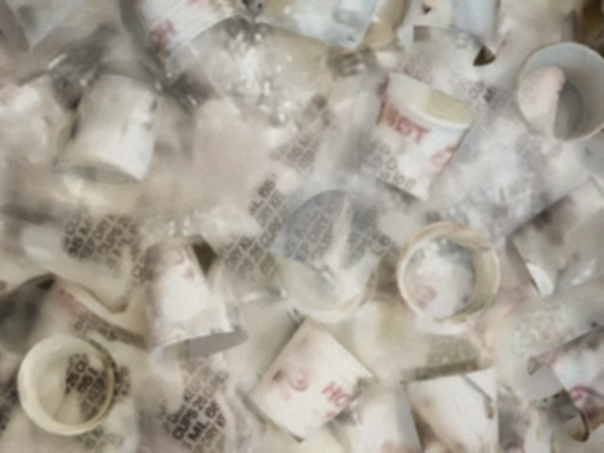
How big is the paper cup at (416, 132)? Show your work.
True size ≈ 5.5 cm
Endpoints: (393, 183), (437, 89)
Size in pixels = √((437 - 393)² + (183 - 89)²) = 104 px
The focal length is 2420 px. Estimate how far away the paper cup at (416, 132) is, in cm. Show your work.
Distance from the camera = focal length × true size / size in pixels = 2420 × 5.5 / 104 = 128.0 cm
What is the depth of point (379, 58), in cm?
131.4
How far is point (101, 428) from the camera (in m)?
1.329
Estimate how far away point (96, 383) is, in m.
1.333
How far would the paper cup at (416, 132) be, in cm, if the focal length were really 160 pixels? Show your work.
Distance from the camera = focal length × true size / size in pixels = 160 × 5.5 / 104 = 8.5 cm
